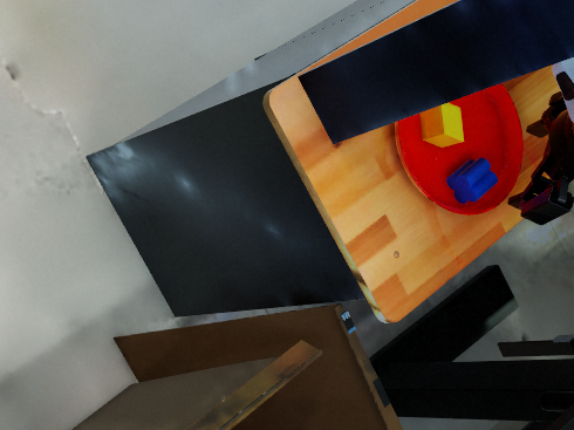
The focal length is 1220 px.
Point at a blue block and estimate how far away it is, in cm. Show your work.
Pixel: (476, 182)
Edges: (454, 195), (490, 165)
Size in the image = √((490 − 454)² + (195 − 165)²) = 47 px
Physical size ≈ 5.2 cm
Distance from the camera = focal length × physical size ÷ size in the image = 1220 × 5.2 ÷ 47 = 135.0 cm
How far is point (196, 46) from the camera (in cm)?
191.1
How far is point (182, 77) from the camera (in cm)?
189.1
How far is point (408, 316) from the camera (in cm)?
204.4
